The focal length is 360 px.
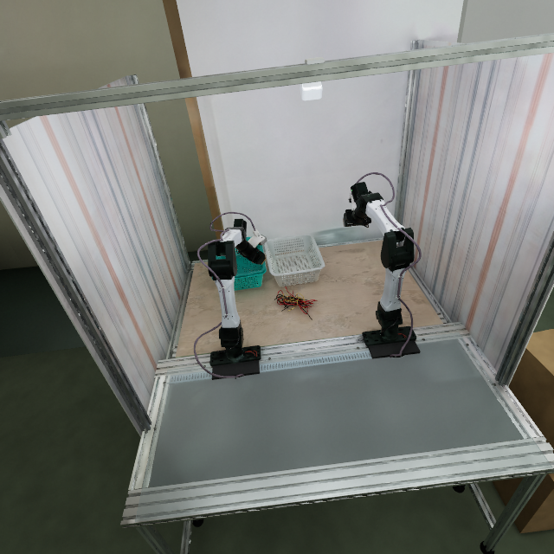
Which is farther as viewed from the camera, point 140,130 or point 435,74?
point 140,130

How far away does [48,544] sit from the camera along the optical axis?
1.640 m

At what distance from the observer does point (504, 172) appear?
3.639ft

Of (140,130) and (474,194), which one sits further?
(140,130)

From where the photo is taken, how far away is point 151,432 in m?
1.204

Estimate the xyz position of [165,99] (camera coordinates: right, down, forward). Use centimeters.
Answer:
(-20.6, -32.9, 66.5)

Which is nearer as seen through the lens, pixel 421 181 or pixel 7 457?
pixel 421 181

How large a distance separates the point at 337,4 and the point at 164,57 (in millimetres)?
1675

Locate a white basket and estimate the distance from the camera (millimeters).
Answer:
(269,247), 1960 millimeters

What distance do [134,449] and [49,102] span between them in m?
1.868

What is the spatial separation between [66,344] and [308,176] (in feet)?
7.234

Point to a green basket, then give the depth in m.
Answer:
(260, 280), 1.751 m

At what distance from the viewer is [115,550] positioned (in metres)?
1.594

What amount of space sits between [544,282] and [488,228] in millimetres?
315

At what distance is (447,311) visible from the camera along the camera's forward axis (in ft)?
5.172

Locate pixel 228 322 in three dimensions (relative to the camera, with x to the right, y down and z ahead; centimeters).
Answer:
(-17.8, 16.8, 132.9)

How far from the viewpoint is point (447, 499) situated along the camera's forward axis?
5.350 ft

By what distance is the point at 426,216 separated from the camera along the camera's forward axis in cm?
168.1

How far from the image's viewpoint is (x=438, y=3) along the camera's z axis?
1.508m
